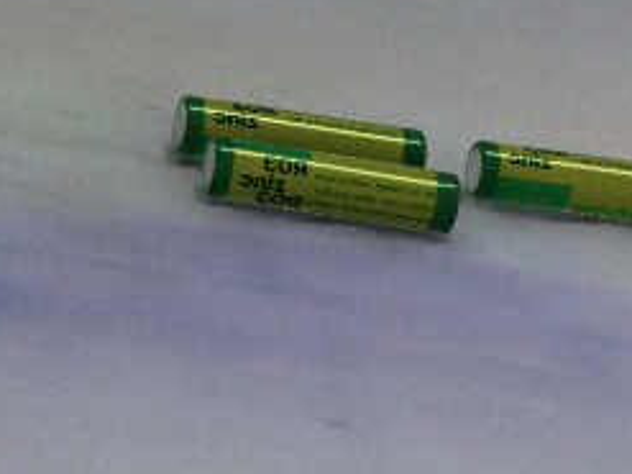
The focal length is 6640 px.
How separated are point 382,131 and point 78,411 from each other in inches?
5.79

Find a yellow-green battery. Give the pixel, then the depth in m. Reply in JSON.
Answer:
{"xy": [397, 198], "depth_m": 1.108}

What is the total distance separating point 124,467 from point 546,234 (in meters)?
0.169

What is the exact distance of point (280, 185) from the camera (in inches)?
43.46

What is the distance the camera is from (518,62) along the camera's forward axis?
1223mm

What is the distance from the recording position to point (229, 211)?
1.102m

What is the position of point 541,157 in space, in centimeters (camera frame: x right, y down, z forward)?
(3.9, -1.4, 113.7)

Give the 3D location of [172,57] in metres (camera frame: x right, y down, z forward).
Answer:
(-0.025, -0.032, 1.177)

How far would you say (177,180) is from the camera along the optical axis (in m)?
1.111

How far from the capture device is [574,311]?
3.587 ft

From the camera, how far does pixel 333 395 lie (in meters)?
1.028

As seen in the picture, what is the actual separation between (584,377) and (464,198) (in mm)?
82

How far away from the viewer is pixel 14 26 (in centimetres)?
117.3

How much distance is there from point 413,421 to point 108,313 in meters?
0.053

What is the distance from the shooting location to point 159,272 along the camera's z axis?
1.064 meters
